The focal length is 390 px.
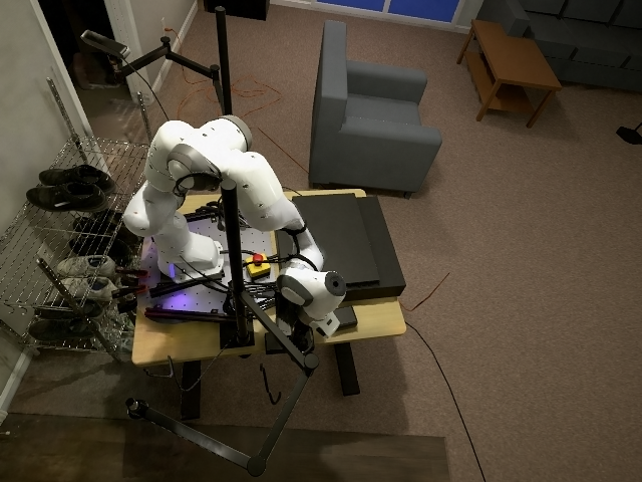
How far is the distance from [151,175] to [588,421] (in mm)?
2354

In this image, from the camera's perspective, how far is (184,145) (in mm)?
797

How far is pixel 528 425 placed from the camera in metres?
1.962

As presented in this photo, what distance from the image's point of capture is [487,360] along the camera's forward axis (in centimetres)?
213.8

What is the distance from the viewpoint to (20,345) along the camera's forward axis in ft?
5.798

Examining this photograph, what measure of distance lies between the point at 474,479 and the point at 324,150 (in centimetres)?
189.2

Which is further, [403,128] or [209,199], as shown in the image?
[403,128]

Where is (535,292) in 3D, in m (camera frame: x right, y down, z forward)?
(1.350, 0.326, 2.457)

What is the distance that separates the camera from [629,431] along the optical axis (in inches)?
79.25

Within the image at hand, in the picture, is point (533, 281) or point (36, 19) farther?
point (533, 281)

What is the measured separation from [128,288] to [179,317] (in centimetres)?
19.8

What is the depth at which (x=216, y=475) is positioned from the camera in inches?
65.66

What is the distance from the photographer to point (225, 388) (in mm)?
1874

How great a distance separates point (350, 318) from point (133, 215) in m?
0.740

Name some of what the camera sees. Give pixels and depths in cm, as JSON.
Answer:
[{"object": "black shoe", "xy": [64, 329], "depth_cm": 171.4}, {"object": "black sneaker", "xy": [62, 202], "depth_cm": 160.8}, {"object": "wire shoe rack", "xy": [111, 351], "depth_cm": 175.8}]

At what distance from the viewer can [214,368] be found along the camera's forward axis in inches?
75.69

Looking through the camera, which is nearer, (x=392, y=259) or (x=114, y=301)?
(x=392, y=259)

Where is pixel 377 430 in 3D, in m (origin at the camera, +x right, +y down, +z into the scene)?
(0.269, 0.899, 1.853)
